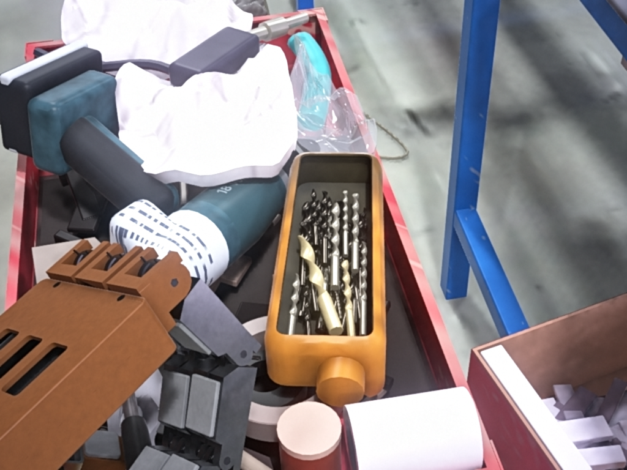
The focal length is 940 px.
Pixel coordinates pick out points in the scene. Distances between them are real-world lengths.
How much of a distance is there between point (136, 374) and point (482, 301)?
49.72 inches

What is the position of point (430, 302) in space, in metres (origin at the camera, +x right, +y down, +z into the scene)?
(0.093, 0.053, 0.739)

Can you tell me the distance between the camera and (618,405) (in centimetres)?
117.0

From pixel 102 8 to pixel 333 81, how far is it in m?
0.268

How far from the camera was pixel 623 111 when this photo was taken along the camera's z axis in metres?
2.114

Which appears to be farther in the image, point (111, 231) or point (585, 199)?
point (585, 199)

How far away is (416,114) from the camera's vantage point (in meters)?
2.131

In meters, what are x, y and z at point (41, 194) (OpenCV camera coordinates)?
(-0.278, -0.041, 0.959)

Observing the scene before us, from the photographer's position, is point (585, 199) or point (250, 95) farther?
point (585, 199)

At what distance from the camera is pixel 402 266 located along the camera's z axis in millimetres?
836

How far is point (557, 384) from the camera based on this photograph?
4.081 feet

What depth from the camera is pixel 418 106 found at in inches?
84.72

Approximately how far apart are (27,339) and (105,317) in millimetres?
57

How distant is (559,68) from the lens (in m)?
2.251

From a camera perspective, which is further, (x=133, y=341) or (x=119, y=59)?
(x=119, y=59)

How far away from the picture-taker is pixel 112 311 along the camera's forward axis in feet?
1.650

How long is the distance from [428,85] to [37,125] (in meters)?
1.516
